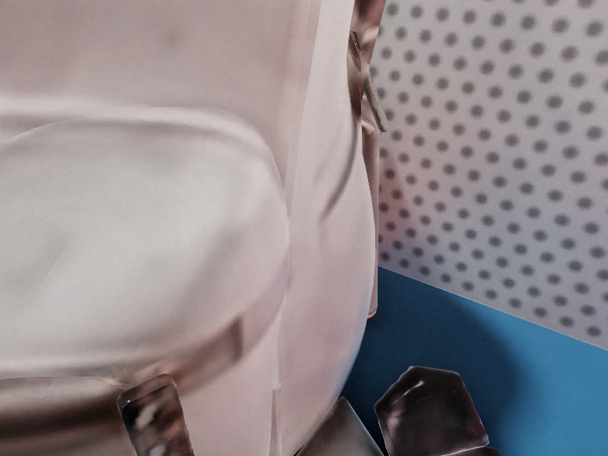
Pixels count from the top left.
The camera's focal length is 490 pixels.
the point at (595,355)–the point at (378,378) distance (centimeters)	9.8
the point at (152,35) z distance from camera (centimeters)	7.5
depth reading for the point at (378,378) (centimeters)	20.9
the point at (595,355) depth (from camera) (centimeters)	22.6
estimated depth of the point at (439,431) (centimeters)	16.4
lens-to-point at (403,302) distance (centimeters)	25.0
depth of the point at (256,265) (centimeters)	8.8
